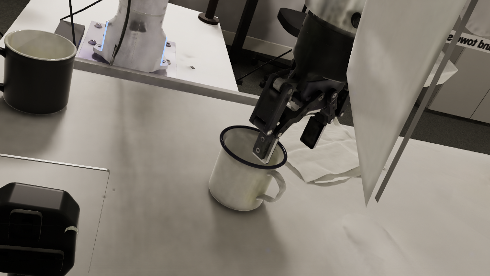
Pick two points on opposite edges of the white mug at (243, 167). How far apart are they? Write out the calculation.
Real size ≈ 9.0 cm
Edge pixels: (216, 161), (282, 177)
Size in pixels = √((282 − 216)² + (177 − 161)²) = 68 px
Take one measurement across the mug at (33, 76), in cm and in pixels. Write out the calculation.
Real size ≈ 12.3 cm
Edge pixels: (27, 112), (41, 30)
Size in pixels = √((41 − 27)² + (112 − 30)²) = 83 px
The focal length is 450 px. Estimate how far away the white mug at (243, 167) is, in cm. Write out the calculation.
Distance from the camera = focal length × real size ÷ size in pixels = 450 × 9.0 ÷ 68 = 59.6 cm
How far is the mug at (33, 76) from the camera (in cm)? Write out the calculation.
Distance from the camera = focal length × real size ÷ size in pixels = 450 × 12.3 ÷ 83 = 66.7 cm
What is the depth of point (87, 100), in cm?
70.8
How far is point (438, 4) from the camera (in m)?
0.210
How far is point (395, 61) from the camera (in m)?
0.243
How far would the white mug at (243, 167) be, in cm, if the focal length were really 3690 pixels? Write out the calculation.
Distance from the camera = focal length × real size ÷ size in pixels = 3690 × 9.0 ÷ 68 = 488.4 cm
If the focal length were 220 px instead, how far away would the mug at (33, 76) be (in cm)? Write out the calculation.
Distance from the camera = focal length × real size ÷ size in pixels = 220 × 12.3 ÷ 83 = 32.6 cm
